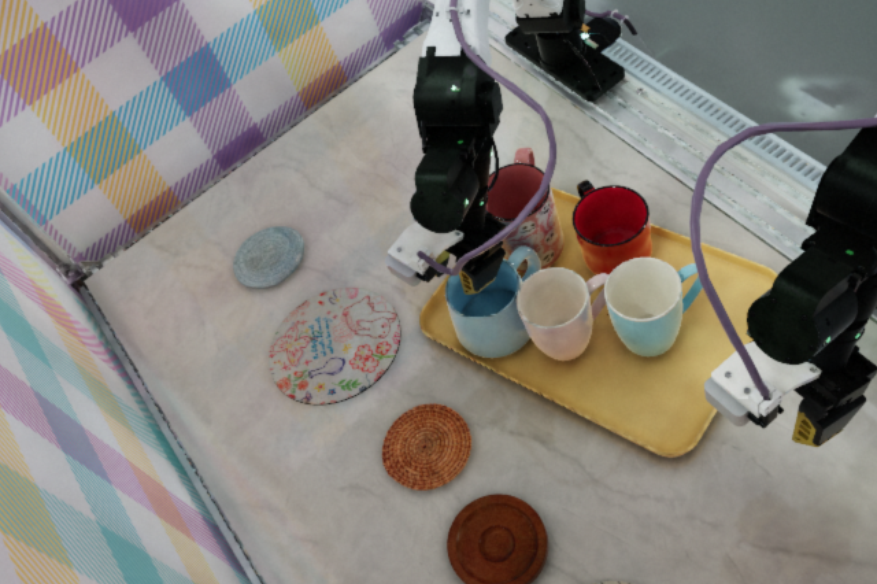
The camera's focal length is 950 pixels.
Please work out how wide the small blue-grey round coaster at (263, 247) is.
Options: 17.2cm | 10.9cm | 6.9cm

10.9cm

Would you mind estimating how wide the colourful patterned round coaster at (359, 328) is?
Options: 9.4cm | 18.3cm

18.3cm

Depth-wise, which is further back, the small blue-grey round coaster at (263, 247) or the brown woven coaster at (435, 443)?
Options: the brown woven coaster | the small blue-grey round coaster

the small blue-grey round coaster

